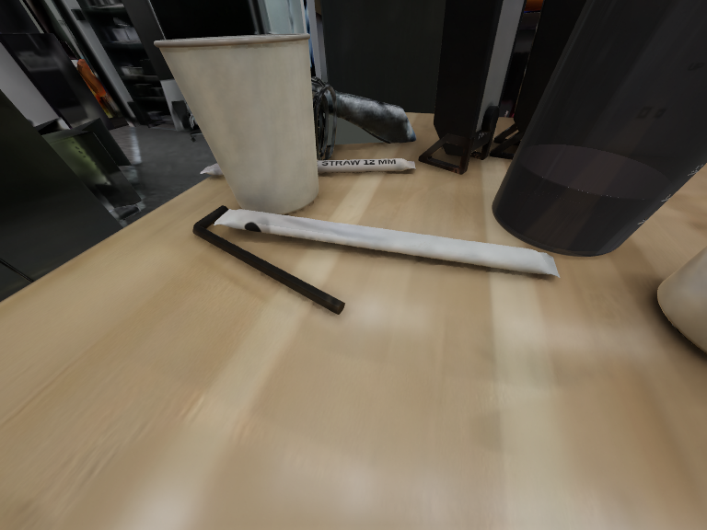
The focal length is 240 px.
Tell me the distance from the camera to the allen key located at <217, 241>.
Options: 18.5 cm | 70.3 cm | 9.5 cm | 36.0 cm
Answer: 18.5 cm
how far away is the spot at pixel <409, 33> from the white tall cup located at <274, 133>
Options: 21.6 cm | 12.7 cm | 62.7 cm | 36.8 cm
Answer: 62.7 cm
Estimate the camera's range to the short wrapped straw located at <380, 167>.
Options: 26.9 cm | 7.4 cm | 11.4 cm | 17.5 cm
Answer: 26.9 cm
what is distance of the white tall cup located at <274, 133> to the camera
Options: 9.3 cm | 17.0 cm
Answer: 17.0 cm
